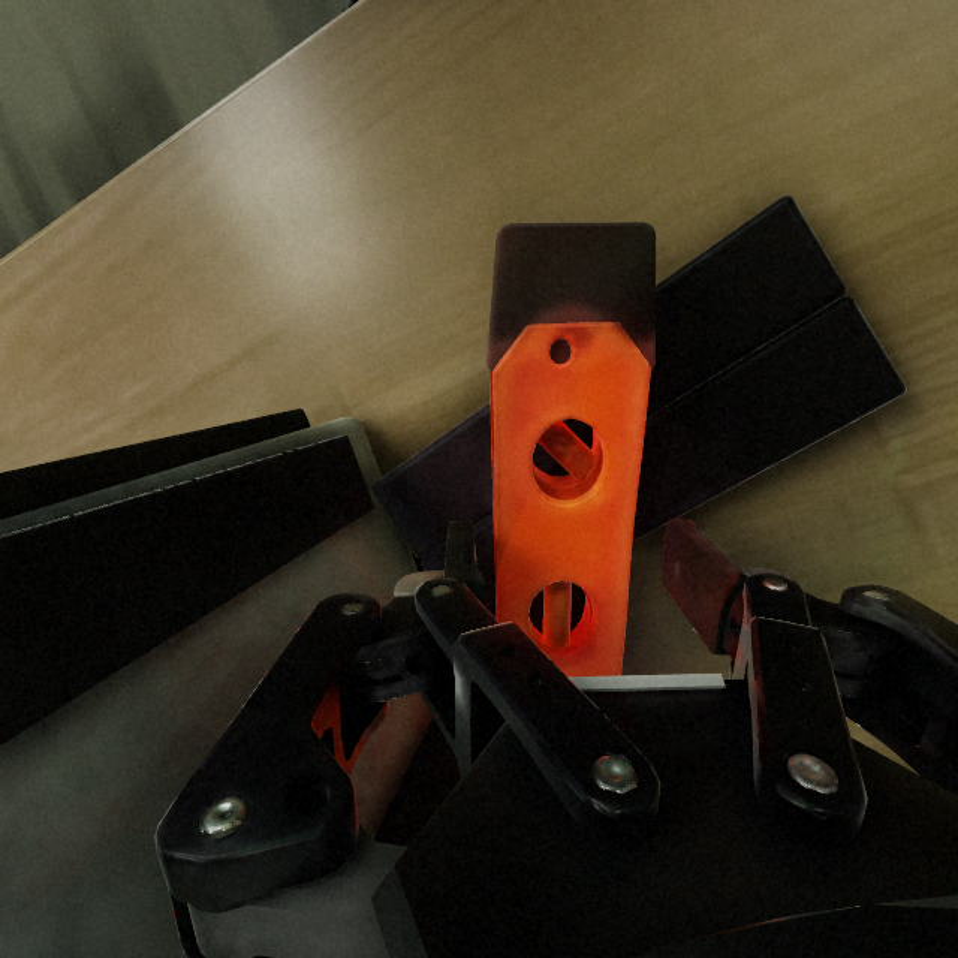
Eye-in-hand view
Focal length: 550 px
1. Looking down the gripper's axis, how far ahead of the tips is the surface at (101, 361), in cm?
Approx. 8.7 cm.
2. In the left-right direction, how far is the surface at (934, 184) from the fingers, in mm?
It comes to 100 mm to the right.
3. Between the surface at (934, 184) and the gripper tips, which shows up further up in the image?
In the image, the surface at (934, 184) appears further up.
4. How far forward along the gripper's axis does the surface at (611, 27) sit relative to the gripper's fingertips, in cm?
4.3 cm more.
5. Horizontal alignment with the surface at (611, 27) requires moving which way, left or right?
Looks like right.
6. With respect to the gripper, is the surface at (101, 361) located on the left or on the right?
My answer: left.
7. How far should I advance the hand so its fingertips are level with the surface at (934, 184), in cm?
It's 1.4 cm.
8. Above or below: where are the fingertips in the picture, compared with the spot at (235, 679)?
In the picture, the fingertips are above the spot at (235, 679).
